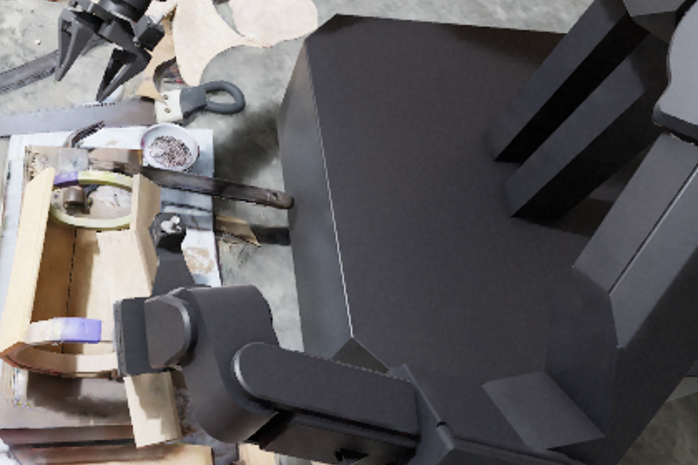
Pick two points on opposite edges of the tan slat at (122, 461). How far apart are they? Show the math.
Actual span ≈ 23.4 cm
Edges: (35, 464), (212, 459)
Span in pixels = √((212 − 35)² + (464 − 459)²) = 177 px
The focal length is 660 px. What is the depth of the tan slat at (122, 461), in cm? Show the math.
Depth = focal length × actual span ÷ span in pixels = 660 × 23.4 ÷ 177 = 87.3 cm
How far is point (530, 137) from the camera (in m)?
0.926
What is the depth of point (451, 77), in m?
1.049
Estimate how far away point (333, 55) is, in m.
1.023
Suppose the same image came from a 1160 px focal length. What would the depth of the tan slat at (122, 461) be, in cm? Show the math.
Depth = focal length × actual span ÷ span in pixels = 1160 × 23.4 ÷ 177 = 153.4 cm
